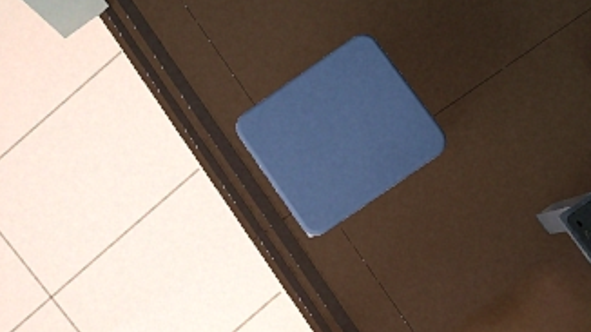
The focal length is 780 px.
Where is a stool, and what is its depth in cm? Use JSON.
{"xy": [334, 107], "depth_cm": 138.4}
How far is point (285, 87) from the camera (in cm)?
139.8
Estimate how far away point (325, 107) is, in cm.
138.6
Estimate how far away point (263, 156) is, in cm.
139.1
